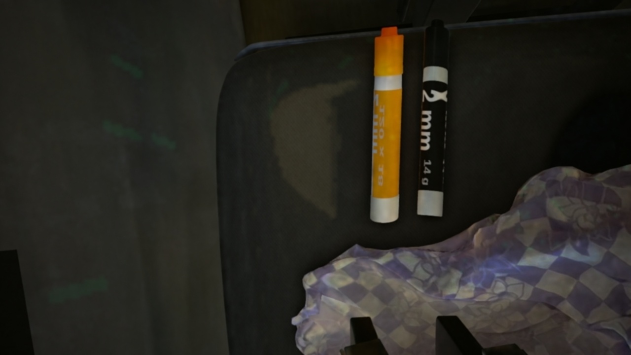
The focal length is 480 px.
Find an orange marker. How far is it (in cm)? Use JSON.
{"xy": [386, 165], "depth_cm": 30.7}
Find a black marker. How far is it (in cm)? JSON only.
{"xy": [433, 60], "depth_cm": 29.4}
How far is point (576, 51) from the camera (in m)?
0.30
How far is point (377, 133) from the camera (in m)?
0.31
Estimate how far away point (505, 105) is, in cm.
30.7
